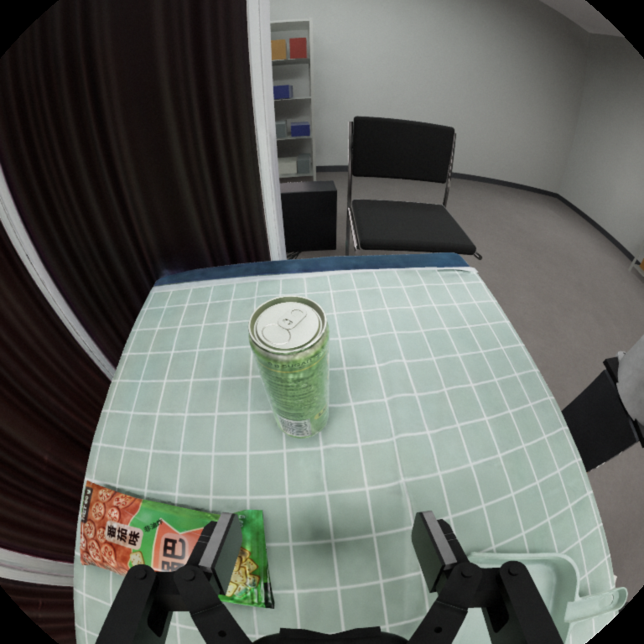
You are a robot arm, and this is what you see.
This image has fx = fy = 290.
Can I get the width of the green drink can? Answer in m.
0.054m
